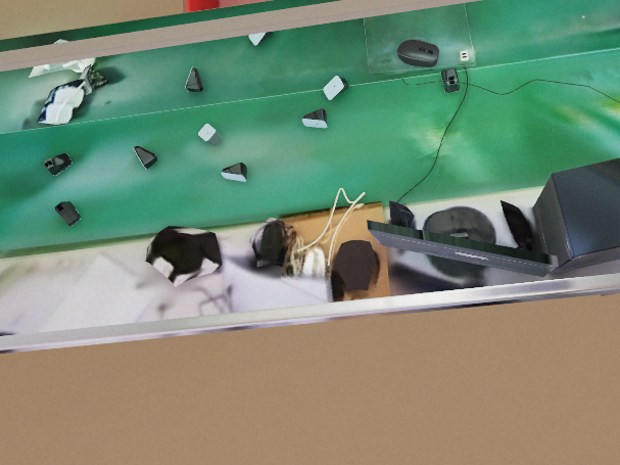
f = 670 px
nearest pick (the black computer case at pixel (574, 214), the dark rounded block at pixel (348, 265)): The black computer case.
depth order point (79, 71) vs the black monitor at pixel (476, 243) - farther: Point (79, 71).
the brown board at pixel (305, 226) ↔ the black monitor at pixel (476, 243) distance: 0.6 m.
